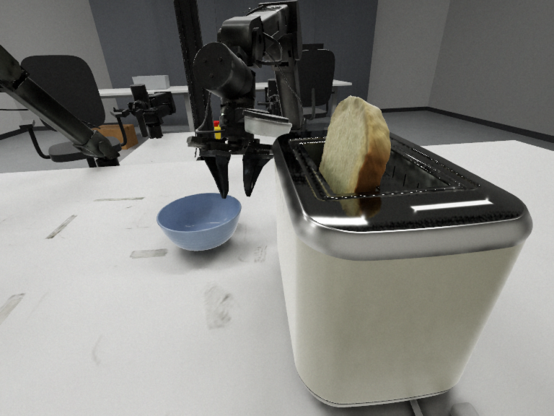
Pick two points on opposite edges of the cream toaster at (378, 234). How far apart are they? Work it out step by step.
True size: about 23.7 cm
Opposite edges: (305, 386), (421, 147)
Size in the image = sqrt((421 - 305)^2 + (386 - 147)^2) = 266 px
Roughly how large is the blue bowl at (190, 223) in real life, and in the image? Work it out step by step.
True size: about 12.6 cm
Opposite edges: (156, 221), (238, 221)
Size in the image = 238 - 156 = 82 px
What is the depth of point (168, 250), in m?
0.450
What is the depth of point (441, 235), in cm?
15.1
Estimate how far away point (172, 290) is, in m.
0.369
